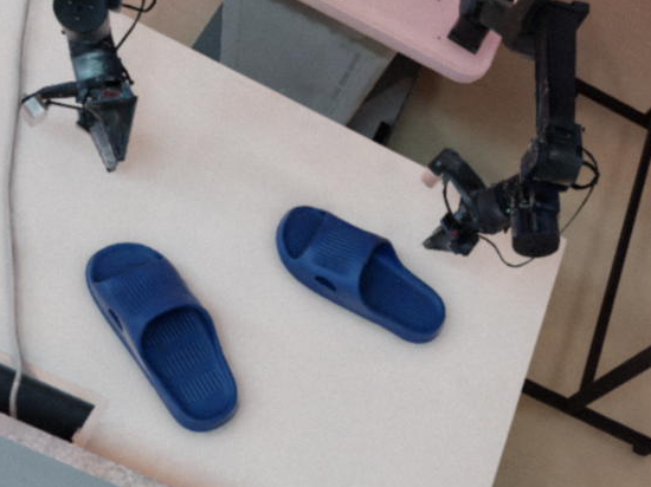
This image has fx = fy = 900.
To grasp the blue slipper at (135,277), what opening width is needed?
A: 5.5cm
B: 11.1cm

B: 11.1cm

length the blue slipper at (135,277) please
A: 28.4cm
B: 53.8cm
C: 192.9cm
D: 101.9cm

A: 28.4cm

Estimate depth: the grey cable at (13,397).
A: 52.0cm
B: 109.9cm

B: 109.9cm

